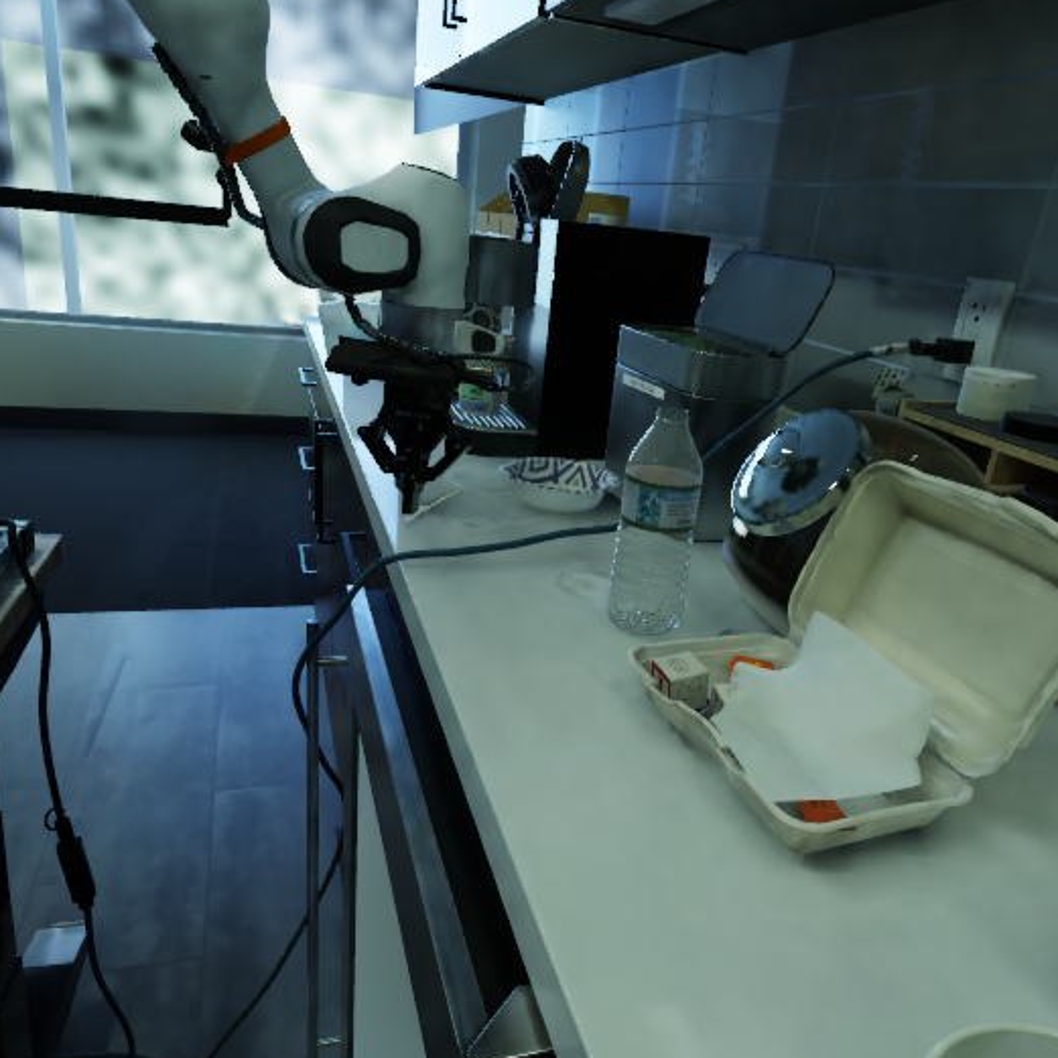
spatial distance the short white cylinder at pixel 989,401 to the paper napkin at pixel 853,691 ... 40.4 cm
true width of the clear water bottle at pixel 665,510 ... 6.3 cm
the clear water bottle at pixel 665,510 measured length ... 19.6 cm
